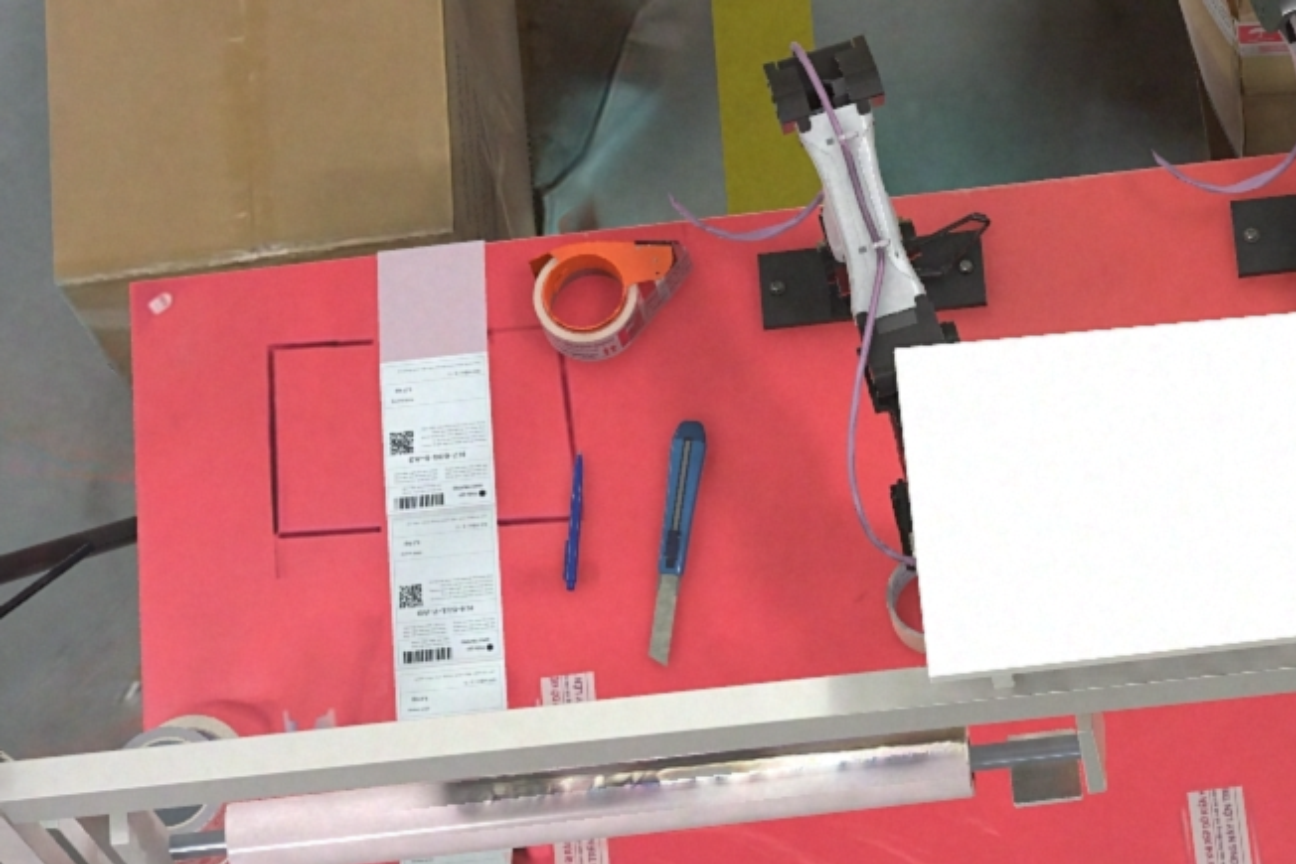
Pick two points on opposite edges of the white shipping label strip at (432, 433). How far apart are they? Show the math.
Actual size ≈ 10.0 cm
Endpoints: (383, 436), (490, 430)
Apparent size = sqrt((490 - 383)^2 + (436 - 430)^2) = 107 px
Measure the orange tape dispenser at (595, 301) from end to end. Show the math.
Actual size ≈ 12.7 cm
Endpoints: (535, 303), (669, 299)
Apparent size = sqrt((669 - 535)^2 + (303 - 299)^2) = 134 px
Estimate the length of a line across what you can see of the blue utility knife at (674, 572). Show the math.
Actual size ≈ 23.4 cm
Endpoints: (664, 665), (691, 421)
Apparent size = sqrt((691 - 664)^2 + (665 - 421)^2) = 245 px
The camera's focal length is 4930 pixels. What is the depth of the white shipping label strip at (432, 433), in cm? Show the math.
Depth = focal length * actual size / apparent size = 4930 * 10.0 / 107 = 460.7 cm
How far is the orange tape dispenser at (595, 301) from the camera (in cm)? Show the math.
Depth = focal length * actual size / apparent size = 4930 * 12.7 / 134 = 467.2 cm
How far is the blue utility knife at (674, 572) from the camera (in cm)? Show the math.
Depth = focal length * actual size / apparent size = 4930 * 23.4 / 245 = 470.9 cm
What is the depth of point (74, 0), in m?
5.095
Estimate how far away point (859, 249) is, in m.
4.144
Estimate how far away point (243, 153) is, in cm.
500.8
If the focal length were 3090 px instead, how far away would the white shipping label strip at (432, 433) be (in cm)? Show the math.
Depth = focal length * actual size / apparent size = 3090 * 10.0 / 107 = 288.8 cm
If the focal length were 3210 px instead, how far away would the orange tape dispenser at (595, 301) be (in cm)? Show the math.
Depth = focal length * actual size / apparent size = 3210 * 12.7 / 134 = 304.2 cm
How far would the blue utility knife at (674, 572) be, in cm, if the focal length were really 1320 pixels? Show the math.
Depth = focal length * actual size / apparent size = 1320 * 23.4 / 245 = 126.1 cm
